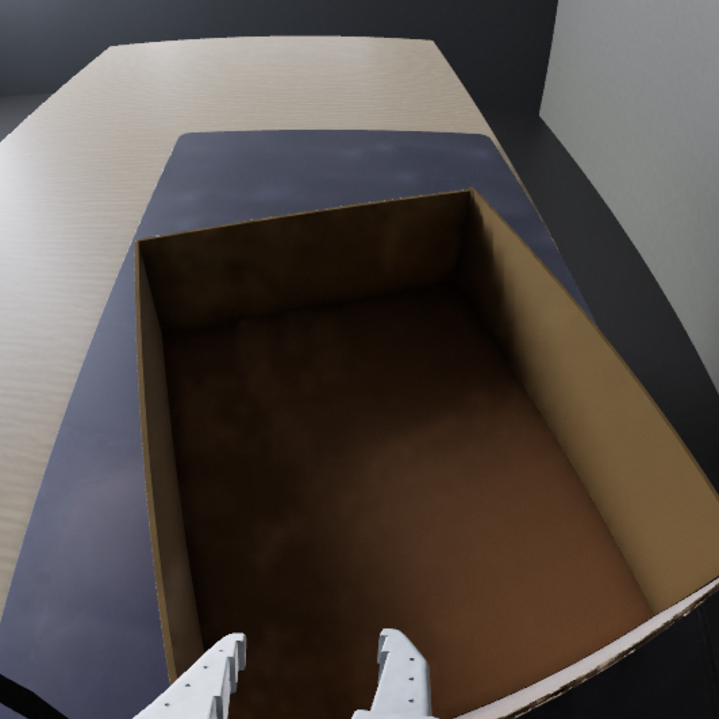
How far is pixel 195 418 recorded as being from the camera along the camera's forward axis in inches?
12.82

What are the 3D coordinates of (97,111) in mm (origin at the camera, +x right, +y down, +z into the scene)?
(-383, -363, 660)

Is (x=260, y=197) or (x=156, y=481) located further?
(x=260, y=197)

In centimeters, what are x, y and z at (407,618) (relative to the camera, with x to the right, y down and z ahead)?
(2.8, 13.3, 25.5)

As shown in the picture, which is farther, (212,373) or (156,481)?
(212,373)

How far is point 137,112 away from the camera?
2.146 ft

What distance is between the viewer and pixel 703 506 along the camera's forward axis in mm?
217

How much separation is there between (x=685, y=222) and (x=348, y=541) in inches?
65.73

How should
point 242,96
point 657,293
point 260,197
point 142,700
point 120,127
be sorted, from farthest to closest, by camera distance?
point 657,293
point 242,96
point 120,127
point 260,197
point 142,700

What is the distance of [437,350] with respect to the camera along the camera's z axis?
37.9 centimetres

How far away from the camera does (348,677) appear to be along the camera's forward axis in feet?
0.76

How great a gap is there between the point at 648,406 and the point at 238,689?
0.793 feet

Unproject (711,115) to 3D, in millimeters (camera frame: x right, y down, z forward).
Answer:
(1088, -662, 1248)

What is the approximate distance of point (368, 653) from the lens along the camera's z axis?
0.791ft

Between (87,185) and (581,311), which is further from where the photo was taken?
(87,185)

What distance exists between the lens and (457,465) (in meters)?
0.32

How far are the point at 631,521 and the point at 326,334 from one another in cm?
24.0

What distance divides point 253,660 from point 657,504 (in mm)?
217

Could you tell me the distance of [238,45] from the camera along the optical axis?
2.919 feet

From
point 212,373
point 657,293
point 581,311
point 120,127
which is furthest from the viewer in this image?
point 657,293

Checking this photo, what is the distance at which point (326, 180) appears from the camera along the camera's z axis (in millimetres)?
534

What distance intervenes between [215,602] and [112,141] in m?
0.58

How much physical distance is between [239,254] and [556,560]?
0.27m
